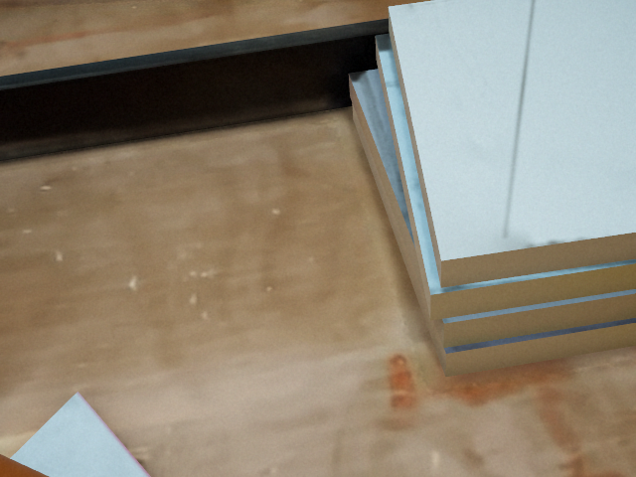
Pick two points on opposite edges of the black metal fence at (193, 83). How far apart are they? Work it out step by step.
Actual span ≈ 5.1 cm
Endpoints: (188, 47), (200, 129)
Apparent span = sqrt((200 - 188)^2 + (129 - 47)^2) = 83 px
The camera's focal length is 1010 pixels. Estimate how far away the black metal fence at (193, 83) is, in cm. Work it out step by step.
Distance from the camera = focal length * actual span / apparent span = 1010 * 5.1 / 83 = 62.1 cm
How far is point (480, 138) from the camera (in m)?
0.480
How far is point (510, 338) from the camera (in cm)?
45.2
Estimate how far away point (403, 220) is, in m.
0.493
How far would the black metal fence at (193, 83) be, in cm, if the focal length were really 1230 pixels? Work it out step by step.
Distance from the camera = focal length * actual span / apparent span = 1230 * 5.1 / 83 = 75.6 cm
